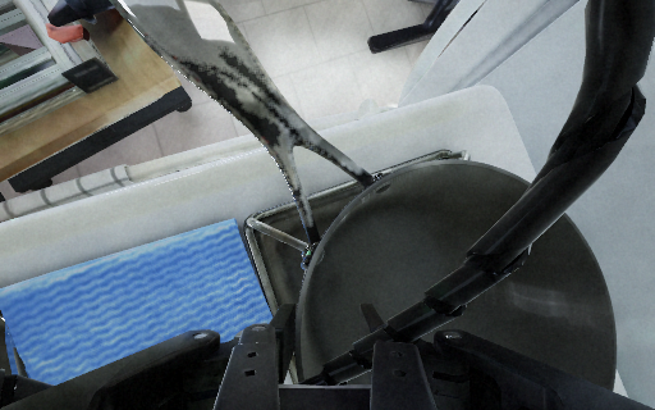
Question: How far does the surface at <71, 381> lie from the point of view of this shot? [centimeters] Reply in plain English.
Answer: It's roughly 6.4 cm from the lens.

Question: Compare the depth of the burner grate at <250, 237> and the surface at <214, 351>. Which is farther? Reply in plain English.
Answer: Looks like the burner grate at <250, 237>.

Question: From this vantage point, how far off is the surface at <346, 315>? [centimeters] Reply in plain English.
Answer: Approximately 19.9 cm.

Question: Tell which is farther away: the surface at <137, 256> or the surface at <517, 108>. Reply in plain English.
Answer: The surface at <517, 108> is the more distant one.

Question: From this vantage point, how far off is the surface at <535, 264>? [centimeters] Reply in plain English.
Answer: Around 17.9 cm.

Question: For this image, is the surface at <257, 100> less than 7 cm away from the camera? (yes/no)
Answer: No.

Question: Can you measure the burner grate at <250, 237> to the surface at <214, 351>? [centimeters] Reply in plain English.
Answer: Roughly 14.5 cm.

